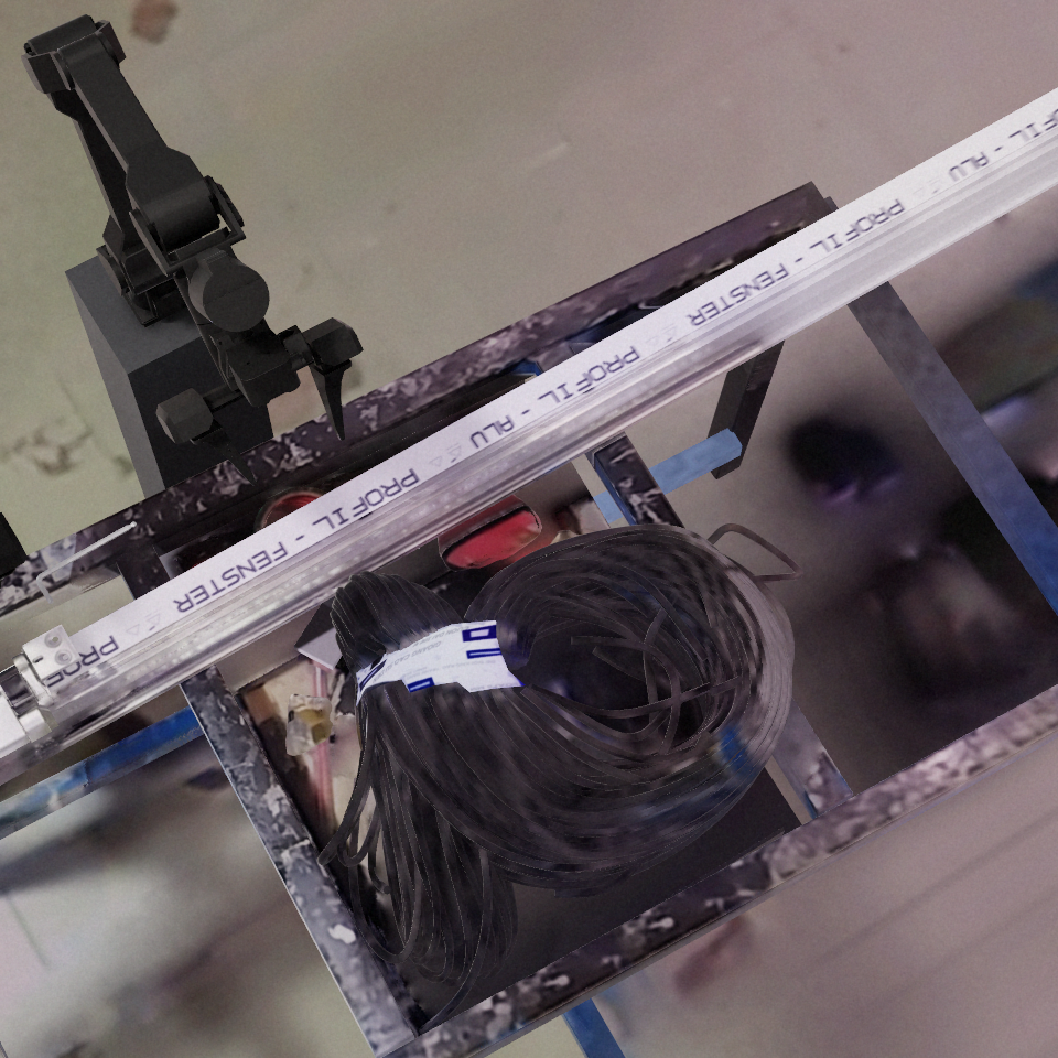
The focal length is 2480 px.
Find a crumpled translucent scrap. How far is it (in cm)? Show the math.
Location: (303, 729)
Opposite edges: (308, 750), (311, 696)
Apparent span = sqrt((311 - 308)^2 + (750 - 696)^2) = 54 px
Actual span ≈ 5.5 cm
Depth = focal length * actual span / apparent span = 2480 * 5.5 / 54 = 252.6 cm
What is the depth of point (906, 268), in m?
2.680
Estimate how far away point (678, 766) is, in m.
2.401
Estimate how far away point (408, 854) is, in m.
2.333
